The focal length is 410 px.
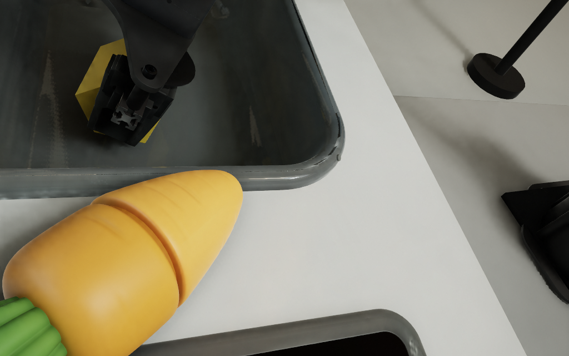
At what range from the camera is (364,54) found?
0.240m

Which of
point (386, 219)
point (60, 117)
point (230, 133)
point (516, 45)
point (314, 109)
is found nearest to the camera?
point (386, 219)

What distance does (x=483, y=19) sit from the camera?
609mm

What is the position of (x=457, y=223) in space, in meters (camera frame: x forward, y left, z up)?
(0.180, -0.075, -0.020)

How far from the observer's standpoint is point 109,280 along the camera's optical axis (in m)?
0.089

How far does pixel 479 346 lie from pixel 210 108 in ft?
0.648

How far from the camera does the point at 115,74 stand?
0.164 meters

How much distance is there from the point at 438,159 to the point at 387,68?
5.30 inches

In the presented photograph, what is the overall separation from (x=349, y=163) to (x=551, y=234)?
25.0 centimetres

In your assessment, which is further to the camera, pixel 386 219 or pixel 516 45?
pixel 516 45

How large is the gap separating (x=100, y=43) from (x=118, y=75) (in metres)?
0.131

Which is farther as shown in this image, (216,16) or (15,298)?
(216,16)

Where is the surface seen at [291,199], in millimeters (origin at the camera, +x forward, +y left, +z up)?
(163, -3, -9)

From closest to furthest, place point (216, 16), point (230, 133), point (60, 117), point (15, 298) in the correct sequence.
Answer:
1. point (15, 298)
2. point (60, 117)
3. point (230, 133)
4. point (216, 16)

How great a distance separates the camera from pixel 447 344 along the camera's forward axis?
0.145 m

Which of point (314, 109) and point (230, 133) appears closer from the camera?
point (314, 109)

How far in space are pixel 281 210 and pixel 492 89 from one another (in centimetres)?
42.2

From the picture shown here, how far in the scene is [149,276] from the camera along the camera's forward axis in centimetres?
9.5

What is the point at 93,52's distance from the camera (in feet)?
0.872

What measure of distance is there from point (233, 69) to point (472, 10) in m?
0.481

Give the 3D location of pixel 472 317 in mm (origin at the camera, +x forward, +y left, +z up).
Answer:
(154, -70, -52)

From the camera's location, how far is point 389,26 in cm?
51.8

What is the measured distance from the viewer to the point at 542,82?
1.778 feet
